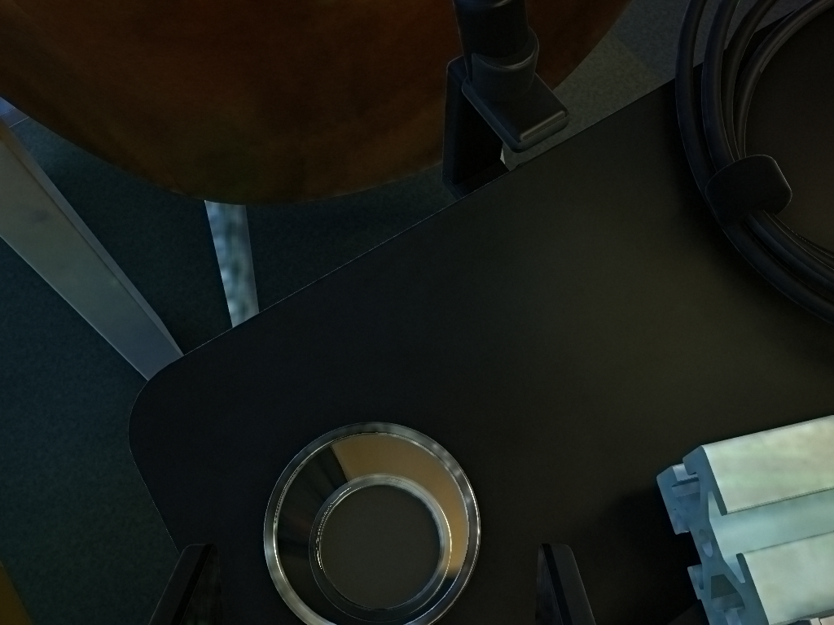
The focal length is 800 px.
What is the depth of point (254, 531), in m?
0.221
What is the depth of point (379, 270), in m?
0.251
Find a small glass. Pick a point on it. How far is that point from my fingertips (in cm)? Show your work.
Where the fingertips would meet: pixel (382, 563), depth ≈ 17.3 cm
Small glass: pixel (353, 507), depth ≈ 21.4 cm
Ahead = object depth - fingertip depth = 21.4 - 17.3 = 4.1 cm
Right of the fingertips ≈ -1.0 cm
Down from the fingertips ≈ -0.2 cm
Straight-line distance = sqrt(ahead^2 + right^2 + down^2) = sqrt(4.1^2 + (-1.0)^2 + (-0.2)^2) = 4.2 cm
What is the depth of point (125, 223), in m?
1.142
